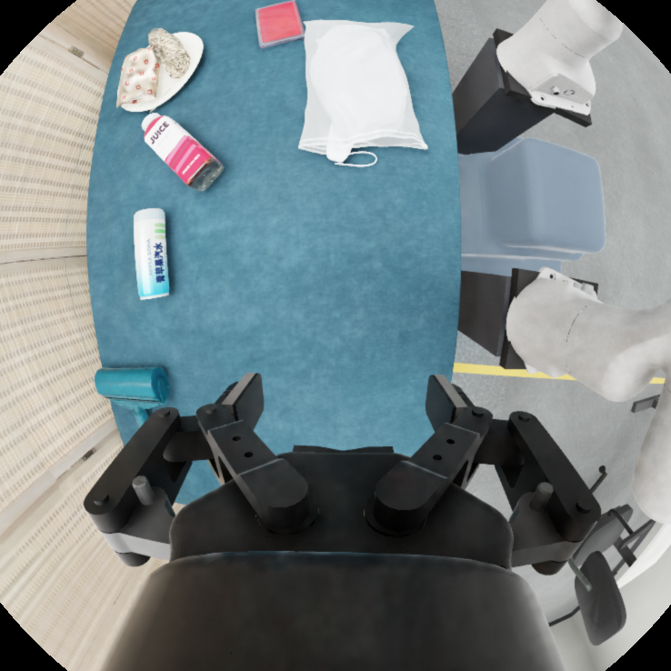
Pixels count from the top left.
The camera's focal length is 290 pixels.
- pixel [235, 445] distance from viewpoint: 7 centimeters
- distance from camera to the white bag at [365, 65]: 29 centimeters
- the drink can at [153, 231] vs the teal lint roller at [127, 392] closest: The drink can
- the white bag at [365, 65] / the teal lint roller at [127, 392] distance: 67 centimeters
